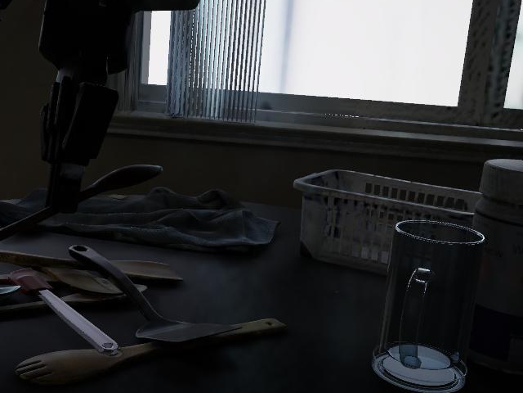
Prompt: which one closer to camera, the wooden spatula at <17, 257> or the wooden fork?
A) the wooden spatula B) the wooden fork
Response: B)

Prompt: ok so the clear glass mug and the white plastic basket, which one is further away from the camera in this shot
A) the clear glass mug B) the white plastic basket
Response: B)

Prompt: Quick check: width of the clear glass mug?
A) 0.124 metres B) 0.184 metres C) 0.084 metres D) 0.271 metres
Response: C)

